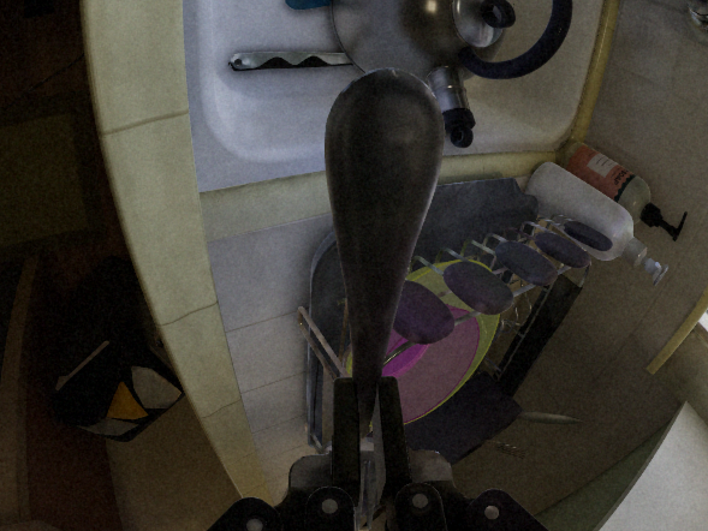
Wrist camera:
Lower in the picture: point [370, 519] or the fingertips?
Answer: Point [370, 519] is lower in the picture.
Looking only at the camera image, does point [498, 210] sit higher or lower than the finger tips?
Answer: In the camera image, point [498, 210] appears higher than the finger tips.
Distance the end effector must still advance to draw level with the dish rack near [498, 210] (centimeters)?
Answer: Approximately 27.8 centimeters.
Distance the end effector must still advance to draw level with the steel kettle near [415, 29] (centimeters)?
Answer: Approximately 29.0 centimeters.
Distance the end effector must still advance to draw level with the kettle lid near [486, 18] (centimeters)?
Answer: Approximately 28.6 centimeters.
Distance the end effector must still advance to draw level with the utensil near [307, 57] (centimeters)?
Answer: Approximately 36.3 centimeters.
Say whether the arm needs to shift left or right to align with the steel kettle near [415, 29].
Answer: Should be right.
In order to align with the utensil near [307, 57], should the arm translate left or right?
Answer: I'm going with left.
